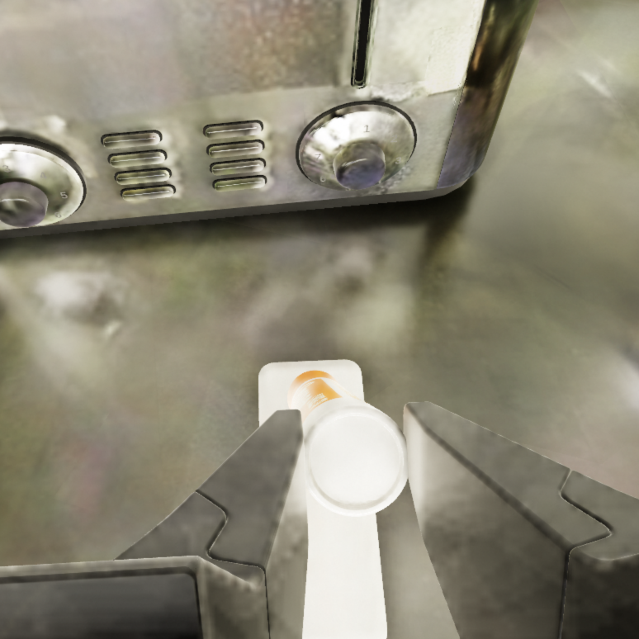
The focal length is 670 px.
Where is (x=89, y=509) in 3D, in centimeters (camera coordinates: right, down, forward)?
(-8.7, 7.2, 24.9)

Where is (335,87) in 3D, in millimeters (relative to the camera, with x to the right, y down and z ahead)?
(6, -87, 250)

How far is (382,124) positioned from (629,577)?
23.4 centimetres

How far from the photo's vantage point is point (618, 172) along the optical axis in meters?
0.337

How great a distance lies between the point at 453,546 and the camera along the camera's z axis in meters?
0.087

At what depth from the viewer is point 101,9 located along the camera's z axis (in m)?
0.209

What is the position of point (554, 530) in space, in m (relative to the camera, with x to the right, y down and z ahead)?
(0.022, 0.019, 0.063)

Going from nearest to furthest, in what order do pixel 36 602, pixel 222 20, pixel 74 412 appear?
pixel 36 602, pixel 222 20, pixel 74 412

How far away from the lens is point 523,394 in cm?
27.7

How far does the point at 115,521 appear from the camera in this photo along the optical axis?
0.811 feet

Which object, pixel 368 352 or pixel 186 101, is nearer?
pixel 186 101

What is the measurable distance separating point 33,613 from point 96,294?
27.6cm

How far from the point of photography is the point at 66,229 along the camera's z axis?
1.004 ft

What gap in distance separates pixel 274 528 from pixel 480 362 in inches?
9.04

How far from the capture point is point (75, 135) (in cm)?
25.4

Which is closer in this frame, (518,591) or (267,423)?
(518,591)

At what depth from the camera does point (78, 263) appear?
304mm

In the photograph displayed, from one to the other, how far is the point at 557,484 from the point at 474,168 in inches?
10.20

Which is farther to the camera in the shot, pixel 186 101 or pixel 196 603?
pixel 186 101

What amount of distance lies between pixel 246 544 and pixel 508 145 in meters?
0.320

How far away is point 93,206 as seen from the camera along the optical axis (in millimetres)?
292

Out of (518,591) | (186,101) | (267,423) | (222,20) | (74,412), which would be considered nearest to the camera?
(518,591)

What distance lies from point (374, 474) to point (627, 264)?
24.5cm
